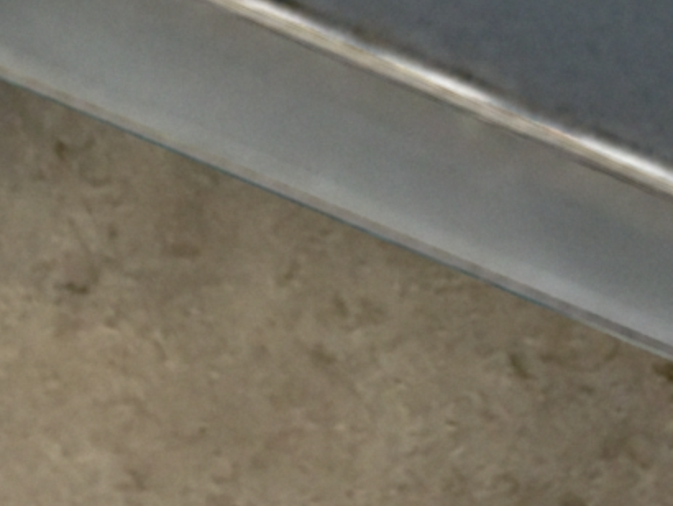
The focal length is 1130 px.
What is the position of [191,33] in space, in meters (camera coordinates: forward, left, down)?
(0.210, 0.027, -0.041)

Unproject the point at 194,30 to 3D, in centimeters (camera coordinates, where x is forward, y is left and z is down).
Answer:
(21.0, 2.6, -4.1)

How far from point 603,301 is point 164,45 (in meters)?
0.095

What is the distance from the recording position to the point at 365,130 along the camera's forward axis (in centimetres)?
21.2

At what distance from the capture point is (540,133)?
0.198m

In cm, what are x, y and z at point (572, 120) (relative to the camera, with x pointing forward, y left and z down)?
(19.1, -3.9, -2.2)

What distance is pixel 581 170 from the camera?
0.213 m

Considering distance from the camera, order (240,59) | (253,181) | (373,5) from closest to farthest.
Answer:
(373,5) < (240,59) < (253,181)

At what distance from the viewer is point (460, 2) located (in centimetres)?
19.0

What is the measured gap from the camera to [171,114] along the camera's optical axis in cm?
21.0

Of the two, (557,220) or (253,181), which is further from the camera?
(253,181)

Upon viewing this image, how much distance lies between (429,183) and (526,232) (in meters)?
0.020

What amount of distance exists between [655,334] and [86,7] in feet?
0.402

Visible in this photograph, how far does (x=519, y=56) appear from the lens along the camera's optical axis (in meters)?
0.190

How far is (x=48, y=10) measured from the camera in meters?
0.209

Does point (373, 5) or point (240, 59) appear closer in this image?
point (373, 5)

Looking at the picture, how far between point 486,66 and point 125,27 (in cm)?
6.8

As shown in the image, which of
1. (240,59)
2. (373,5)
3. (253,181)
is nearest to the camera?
(373,5)

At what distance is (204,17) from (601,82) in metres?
0.073

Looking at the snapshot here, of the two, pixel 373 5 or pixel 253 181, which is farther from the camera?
pixel 253 181

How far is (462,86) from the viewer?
190 millimetres

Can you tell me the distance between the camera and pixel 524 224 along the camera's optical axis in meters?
0.213
